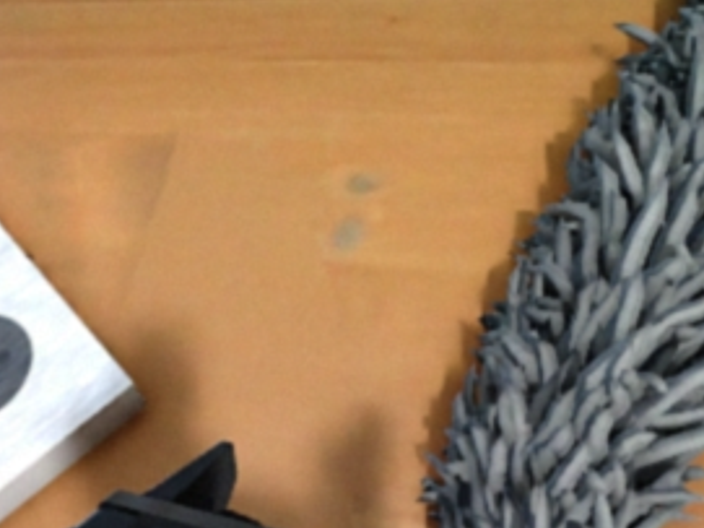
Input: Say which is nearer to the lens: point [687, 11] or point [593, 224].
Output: Point [593, 224].
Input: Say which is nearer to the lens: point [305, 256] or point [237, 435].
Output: Point [237, 435].
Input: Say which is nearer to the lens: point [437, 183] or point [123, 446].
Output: Point [123, 446].
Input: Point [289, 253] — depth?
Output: 45.0 cm.
